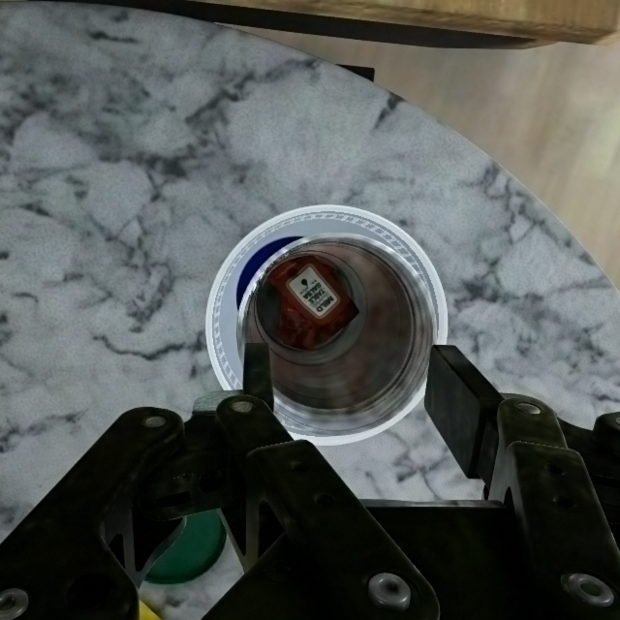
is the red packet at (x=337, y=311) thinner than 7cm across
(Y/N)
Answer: Y
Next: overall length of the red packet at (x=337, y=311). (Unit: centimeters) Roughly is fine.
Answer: Around 6cm long.
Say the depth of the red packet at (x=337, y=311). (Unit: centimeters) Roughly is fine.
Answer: Roughly 37cm.
